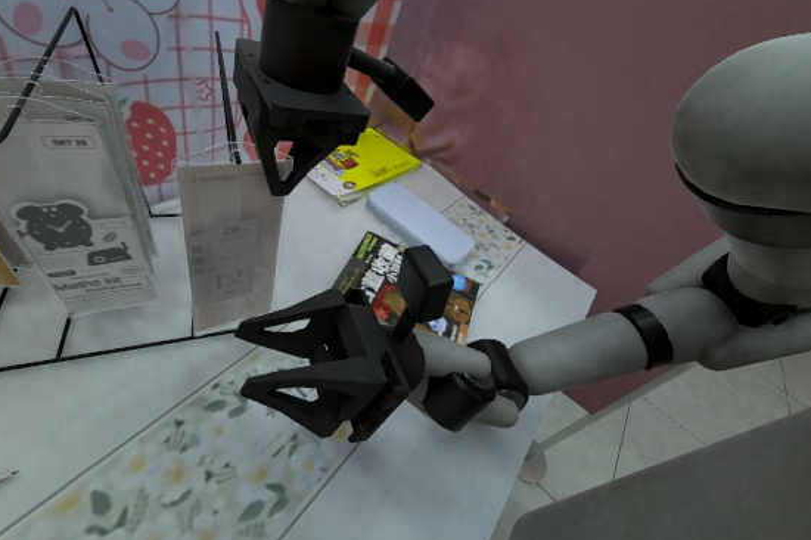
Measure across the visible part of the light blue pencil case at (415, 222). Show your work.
Real size ≈ 20.4 cm
Opposite edges: (372, 190), (464, 258)
Size in pixels = √((464 − 372)² + (258 − 190)²) = 114 px
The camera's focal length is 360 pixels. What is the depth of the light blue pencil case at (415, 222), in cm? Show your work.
Distance = focal length × real size / size in pixels = 360 × 20.4 / 114 = 64.4 cm
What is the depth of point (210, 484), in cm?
32.7
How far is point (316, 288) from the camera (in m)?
0.511
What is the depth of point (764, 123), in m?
0.156
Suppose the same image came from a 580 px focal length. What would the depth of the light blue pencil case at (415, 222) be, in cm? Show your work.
Distance = focal length × real size / size in pixels = 580 × 20.4 / 114 = 103.8 cm
